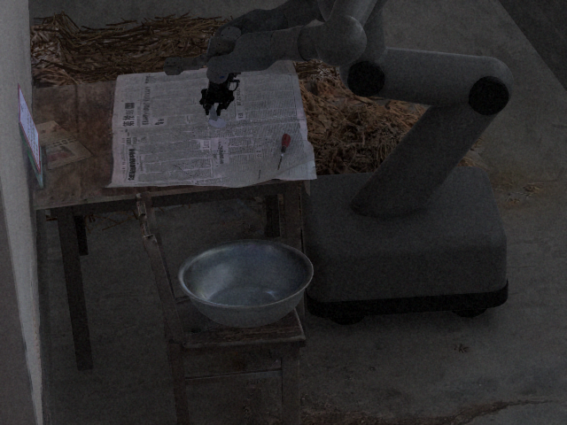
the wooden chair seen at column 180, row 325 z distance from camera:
428 cm
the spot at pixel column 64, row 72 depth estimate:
580 cm
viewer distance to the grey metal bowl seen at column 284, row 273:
454 cm
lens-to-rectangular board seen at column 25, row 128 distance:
444 cm
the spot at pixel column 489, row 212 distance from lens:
481 cm
